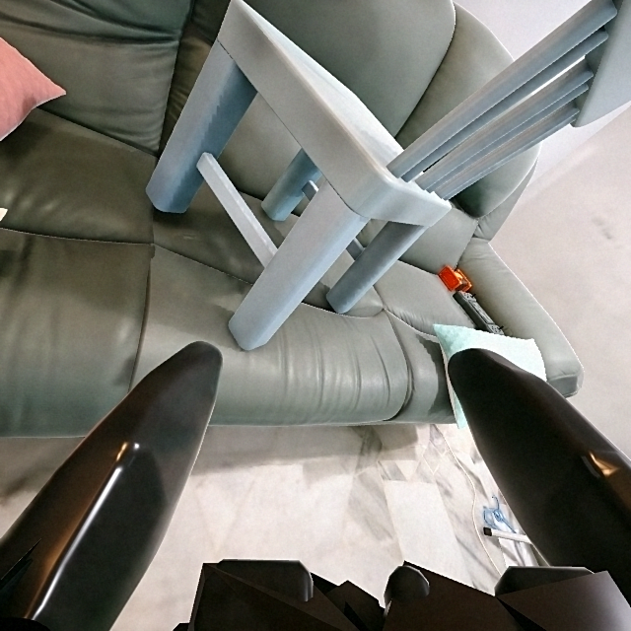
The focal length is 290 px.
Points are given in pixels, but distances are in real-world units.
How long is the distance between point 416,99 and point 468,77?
13.3 cm

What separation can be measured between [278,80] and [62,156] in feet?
1.239

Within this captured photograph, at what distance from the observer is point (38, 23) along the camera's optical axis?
453mm

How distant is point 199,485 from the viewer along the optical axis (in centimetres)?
70.1

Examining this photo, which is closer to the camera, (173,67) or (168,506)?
(168,506)

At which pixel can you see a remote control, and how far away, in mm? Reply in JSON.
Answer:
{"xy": [471, 306], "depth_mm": 1068}

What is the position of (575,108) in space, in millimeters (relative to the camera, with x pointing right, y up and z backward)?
(303, 241, -342)

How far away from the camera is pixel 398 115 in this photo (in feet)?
2.554

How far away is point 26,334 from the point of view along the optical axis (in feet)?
0.986

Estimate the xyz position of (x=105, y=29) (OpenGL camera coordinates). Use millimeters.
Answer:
(-356, 487, -499)

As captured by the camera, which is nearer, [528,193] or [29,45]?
[29,45]

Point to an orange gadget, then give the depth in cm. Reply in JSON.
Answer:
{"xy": [460, 282], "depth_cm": 110.5}

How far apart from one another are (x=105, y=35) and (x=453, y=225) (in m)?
1.048

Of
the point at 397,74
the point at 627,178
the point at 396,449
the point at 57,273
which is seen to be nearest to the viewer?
the point at 57,273

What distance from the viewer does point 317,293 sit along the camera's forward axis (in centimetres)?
64.6

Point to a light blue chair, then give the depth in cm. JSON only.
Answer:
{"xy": [359, 174], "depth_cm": 27.9}

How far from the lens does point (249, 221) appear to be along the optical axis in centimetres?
39.5

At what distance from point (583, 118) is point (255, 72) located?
1.326 feet

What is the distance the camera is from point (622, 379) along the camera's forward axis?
115.4 centimetres

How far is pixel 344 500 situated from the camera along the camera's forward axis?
0.895 metres
